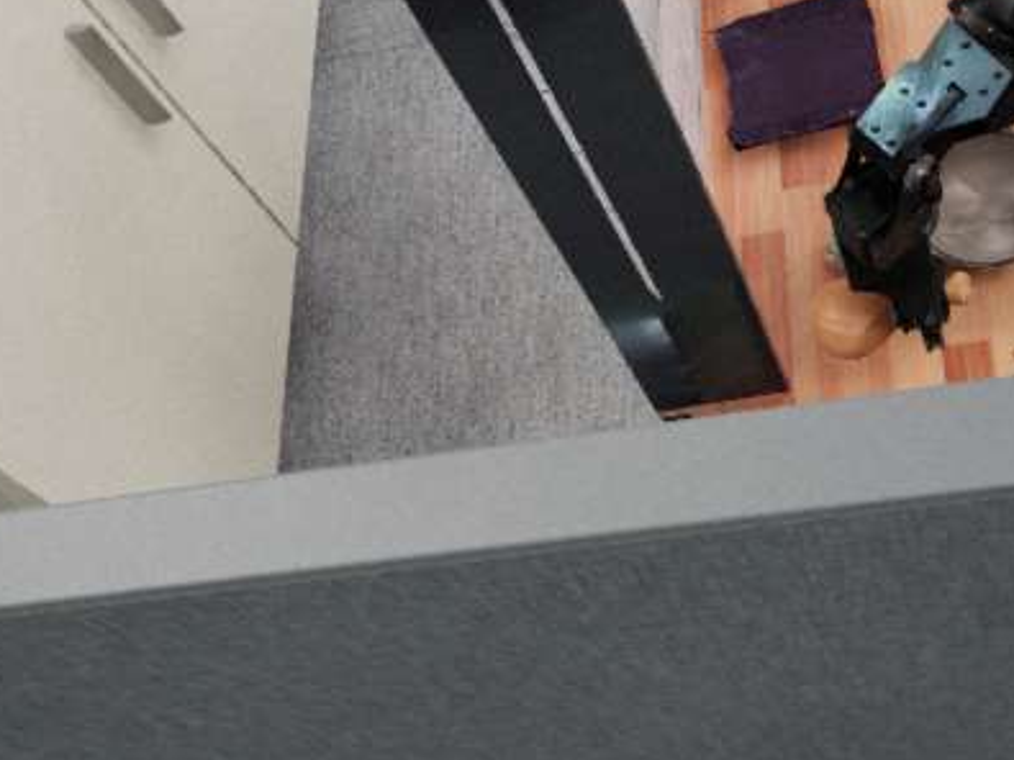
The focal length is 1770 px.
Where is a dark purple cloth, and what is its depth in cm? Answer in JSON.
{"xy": [833, 32], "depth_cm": 119.5}
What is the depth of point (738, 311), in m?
1.01
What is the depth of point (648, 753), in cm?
118.9
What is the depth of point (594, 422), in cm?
176.1
